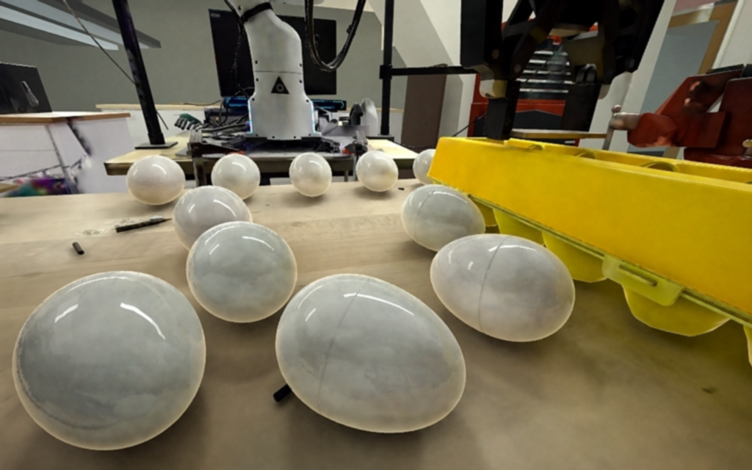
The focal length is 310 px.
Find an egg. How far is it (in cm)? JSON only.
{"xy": [156, 178], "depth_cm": 28.2}
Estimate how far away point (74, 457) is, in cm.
9.1
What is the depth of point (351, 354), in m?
0.082
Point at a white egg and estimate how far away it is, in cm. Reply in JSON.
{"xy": [496, 285], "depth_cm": 12.0}
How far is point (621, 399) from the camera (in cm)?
11.3
